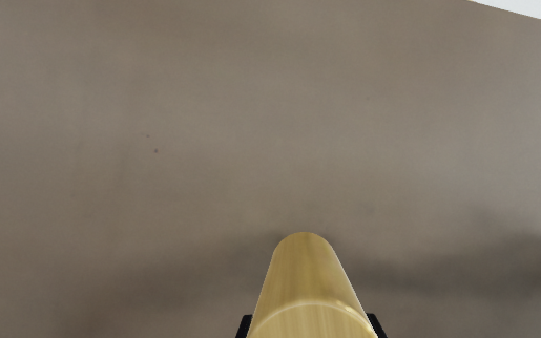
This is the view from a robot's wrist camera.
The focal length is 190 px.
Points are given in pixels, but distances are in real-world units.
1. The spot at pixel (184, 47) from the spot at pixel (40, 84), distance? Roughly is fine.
Approximately 19 cm
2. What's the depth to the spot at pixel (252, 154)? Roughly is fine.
Approximately 29 cm
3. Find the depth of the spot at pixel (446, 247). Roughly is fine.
Approximately 28 cm
